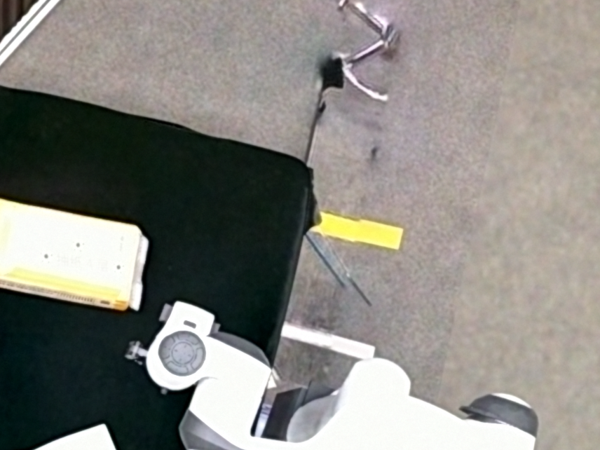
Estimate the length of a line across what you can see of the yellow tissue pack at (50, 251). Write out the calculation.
Actual size ≈ 15.2 cm
Endpoints: (43, 295), (58, 211)
Apparent size = sqrt((58 - 43)^2 + (295 - 211)^2) = 85 px
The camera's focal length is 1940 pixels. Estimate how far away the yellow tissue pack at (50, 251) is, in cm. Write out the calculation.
Distance from the camera = focal length * actual size / apparent size = 1940 * 15.2 / 85 = 346.9 cm
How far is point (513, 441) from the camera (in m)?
2.772
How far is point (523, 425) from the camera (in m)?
2.778
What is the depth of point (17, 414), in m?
3.409
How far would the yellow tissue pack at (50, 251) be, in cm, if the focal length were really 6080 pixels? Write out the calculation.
Distance from the camera = focal length * actual size / apparent size = 6080 * 15.2 / 85 = 1087.2 cm
